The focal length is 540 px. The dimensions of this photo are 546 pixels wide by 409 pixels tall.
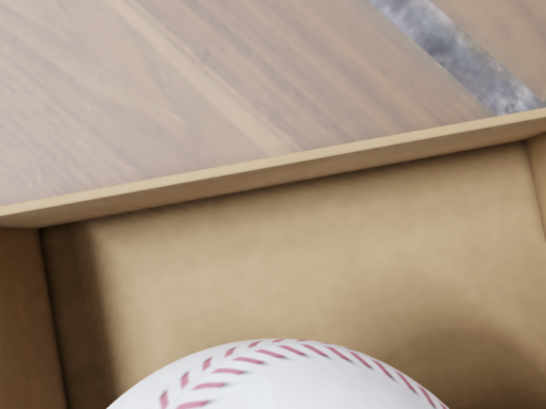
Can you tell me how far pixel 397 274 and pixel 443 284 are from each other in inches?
0.75

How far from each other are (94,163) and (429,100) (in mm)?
140

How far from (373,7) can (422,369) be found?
14.9 cm

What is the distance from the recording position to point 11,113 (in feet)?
0.721

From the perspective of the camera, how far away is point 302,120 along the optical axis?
0.223 meters

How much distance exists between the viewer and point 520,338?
217mm

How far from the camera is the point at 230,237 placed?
21.7 cm

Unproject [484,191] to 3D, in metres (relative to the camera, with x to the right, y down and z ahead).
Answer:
(0.086, -0.005, 0.220)

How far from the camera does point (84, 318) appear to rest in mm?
213

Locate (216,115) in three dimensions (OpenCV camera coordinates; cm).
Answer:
(-2.3, -3.6, 22.2)

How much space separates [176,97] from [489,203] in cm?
13.4

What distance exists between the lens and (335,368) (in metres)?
0.071

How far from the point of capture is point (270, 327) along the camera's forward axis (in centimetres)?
21.5

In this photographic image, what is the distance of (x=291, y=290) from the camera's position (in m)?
0.216

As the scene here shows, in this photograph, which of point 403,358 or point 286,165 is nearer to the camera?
point 286,165

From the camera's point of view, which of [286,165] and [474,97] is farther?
[474,97]

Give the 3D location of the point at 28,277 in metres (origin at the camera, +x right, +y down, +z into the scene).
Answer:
(-0.089, 0.026, 0.198)

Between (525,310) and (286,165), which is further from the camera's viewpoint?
(525,310)

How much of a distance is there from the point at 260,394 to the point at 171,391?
0.012 metres

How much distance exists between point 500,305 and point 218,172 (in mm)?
133

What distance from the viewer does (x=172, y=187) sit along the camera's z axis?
160 millimetres
